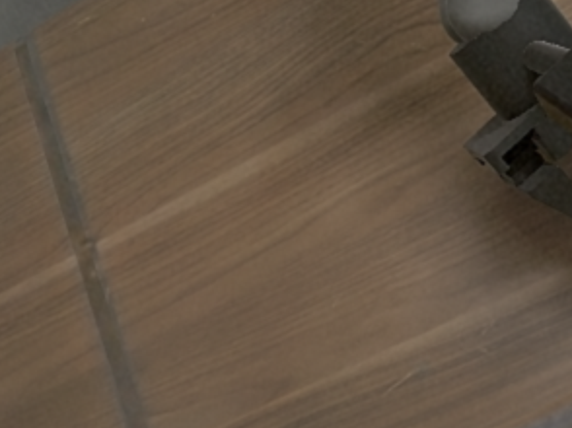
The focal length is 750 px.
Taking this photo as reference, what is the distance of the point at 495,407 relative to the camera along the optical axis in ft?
1.454

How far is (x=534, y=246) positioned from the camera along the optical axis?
462 millimetres

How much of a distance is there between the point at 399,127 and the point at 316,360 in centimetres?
17.1

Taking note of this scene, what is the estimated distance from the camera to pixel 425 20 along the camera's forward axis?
54.3 cm

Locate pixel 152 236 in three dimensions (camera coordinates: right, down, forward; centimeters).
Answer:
(-9.9, 1.8, 59.1)

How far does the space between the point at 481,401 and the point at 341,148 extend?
20.4 cm

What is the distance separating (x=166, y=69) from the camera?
631 millimetres

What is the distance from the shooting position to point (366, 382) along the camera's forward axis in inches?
19.06

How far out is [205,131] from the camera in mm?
598

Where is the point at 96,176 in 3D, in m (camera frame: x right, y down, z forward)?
(-0.148, -0.028, 0.631)

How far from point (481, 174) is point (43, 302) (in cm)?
35.5

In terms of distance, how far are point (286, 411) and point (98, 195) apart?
24.0 cm

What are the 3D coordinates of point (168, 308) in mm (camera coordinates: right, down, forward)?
(-85, 70, 567)

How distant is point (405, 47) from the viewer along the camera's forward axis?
54.3 centimetres

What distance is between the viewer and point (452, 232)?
488mm

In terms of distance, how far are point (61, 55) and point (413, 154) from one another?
33.2cm

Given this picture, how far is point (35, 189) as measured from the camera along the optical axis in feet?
2.146
